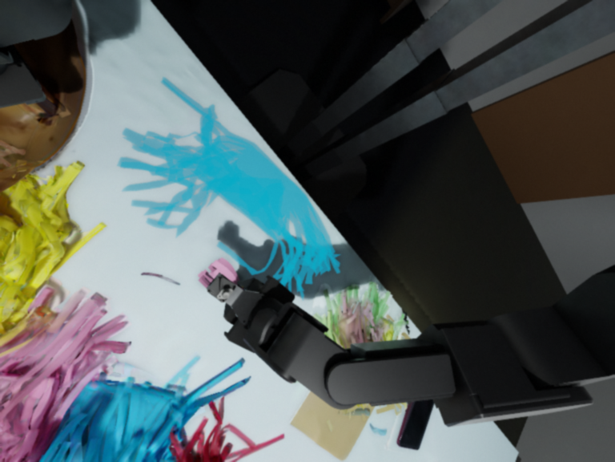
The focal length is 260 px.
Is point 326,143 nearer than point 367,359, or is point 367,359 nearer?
point 367,359

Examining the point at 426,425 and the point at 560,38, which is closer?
the point at 560,38

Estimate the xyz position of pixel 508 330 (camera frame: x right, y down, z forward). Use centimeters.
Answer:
(26.3, 13.0, 33.5)

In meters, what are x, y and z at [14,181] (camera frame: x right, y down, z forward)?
(-0.340, -0.057, 0.298)

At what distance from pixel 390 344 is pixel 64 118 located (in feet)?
1.72

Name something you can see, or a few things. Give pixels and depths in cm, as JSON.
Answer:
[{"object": "black phone", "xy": [416, 422], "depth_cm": 62.8}, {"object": "blue fringed sheet", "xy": [246, 188], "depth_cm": 46.3}]

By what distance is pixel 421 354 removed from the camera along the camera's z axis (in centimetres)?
29.8

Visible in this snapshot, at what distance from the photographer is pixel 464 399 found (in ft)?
0.94

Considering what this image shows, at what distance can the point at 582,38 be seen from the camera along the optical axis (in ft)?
0.95

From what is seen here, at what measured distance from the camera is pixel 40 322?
33.7cm

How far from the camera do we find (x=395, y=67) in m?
0.45

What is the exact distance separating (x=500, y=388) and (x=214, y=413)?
41.3 cm

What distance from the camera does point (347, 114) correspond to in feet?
1.95

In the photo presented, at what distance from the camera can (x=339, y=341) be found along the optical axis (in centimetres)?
51.9

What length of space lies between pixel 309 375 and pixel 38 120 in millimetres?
476

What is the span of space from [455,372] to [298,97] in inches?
42.15

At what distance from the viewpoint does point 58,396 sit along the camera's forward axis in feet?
1.11

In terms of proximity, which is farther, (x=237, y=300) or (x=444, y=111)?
(x=444, y=111)
